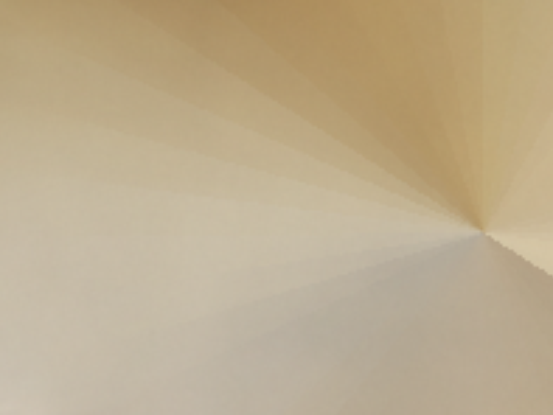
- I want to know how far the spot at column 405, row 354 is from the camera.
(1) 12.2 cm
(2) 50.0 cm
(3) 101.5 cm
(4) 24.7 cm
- 1
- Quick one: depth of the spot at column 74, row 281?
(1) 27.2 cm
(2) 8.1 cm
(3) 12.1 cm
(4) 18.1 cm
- 3
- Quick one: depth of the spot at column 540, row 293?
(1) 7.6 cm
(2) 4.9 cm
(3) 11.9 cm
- 3
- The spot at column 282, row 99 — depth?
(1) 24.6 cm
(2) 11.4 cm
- 2
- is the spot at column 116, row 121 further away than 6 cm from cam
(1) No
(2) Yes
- 2
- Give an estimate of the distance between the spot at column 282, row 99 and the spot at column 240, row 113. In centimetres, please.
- 0.3 cm
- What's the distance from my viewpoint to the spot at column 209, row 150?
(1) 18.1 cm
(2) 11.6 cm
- 2
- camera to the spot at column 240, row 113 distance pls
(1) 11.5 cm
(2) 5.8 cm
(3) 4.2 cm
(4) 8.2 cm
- 1
